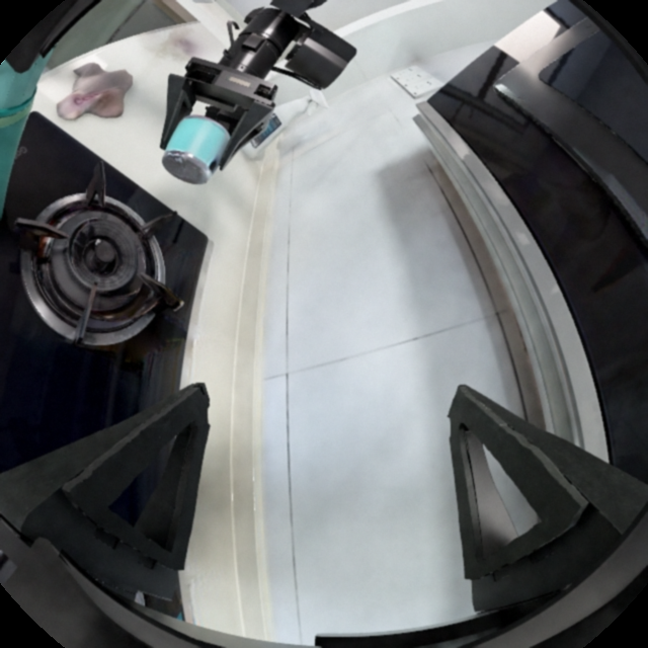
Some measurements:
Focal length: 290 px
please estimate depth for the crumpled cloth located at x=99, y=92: 0.267 m.
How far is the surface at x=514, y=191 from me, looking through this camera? 0.207 m.
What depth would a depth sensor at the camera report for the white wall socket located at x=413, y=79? 0.573 m.
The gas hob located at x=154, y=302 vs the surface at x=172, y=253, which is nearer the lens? The gas hob located at x=154, y=302.
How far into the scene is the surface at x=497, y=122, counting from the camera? 0.225 m.
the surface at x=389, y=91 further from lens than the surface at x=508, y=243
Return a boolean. True
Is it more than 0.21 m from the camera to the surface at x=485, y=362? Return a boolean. True
